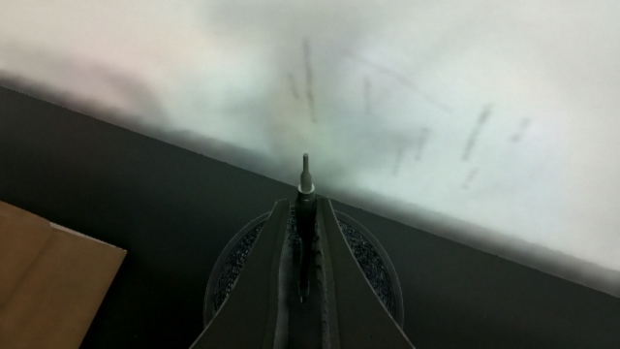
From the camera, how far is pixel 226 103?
231mm

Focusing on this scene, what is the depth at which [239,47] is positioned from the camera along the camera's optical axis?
170mm

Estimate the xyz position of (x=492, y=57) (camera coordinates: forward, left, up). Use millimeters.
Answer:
(120, -81, 52)

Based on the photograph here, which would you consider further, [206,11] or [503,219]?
[503,219]

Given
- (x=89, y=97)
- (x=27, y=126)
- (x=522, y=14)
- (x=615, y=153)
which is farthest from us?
(x=89, y=97)

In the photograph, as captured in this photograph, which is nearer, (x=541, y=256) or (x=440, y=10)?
(x=440, y=10)

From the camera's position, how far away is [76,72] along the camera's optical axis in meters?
0.28

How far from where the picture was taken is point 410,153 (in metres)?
0.20

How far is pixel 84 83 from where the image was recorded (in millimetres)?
302

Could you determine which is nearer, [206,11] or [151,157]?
[206,11]

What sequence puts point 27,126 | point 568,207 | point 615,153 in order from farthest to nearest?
point 27,126 → point 568,207 → point 615,153

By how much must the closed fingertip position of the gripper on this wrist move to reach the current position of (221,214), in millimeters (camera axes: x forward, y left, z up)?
(136, 78, -21)

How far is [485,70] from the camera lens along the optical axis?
126mm

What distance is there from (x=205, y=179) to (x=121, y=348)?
0.14 metres

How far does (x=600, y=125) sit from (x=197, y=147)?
14.08 inches

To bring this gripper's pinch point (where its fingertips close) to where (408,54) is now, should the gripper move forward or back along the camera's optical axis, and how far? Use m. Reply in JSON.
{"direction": "forward", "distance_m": 0.025}

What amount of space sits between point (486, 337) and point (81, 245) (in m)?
0.29

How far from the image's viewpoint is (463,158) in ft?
0.60

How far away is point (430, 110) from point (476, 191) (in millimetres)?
95

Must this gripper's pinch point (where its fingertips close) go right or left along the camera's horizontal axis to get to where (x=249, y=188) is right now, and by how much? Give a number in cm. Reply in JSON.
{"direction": "left", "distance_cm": 5.5}

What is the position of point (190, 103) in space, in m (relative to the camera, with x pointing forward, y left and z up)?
(0.254, 0.112, 0.066)

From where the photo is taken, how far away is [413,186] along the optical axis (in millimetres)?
239

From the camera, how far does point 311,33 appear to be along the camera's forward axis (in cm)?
14.3

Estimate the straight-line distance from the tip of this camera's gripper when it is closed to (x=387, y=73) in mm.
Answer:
91

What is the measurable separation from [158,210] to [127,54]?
0.13 meters

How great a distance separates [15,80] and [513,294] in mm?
632

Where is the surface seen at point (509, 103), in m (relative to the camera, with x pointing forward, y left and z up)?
(0.136, -0.100, 0.036)
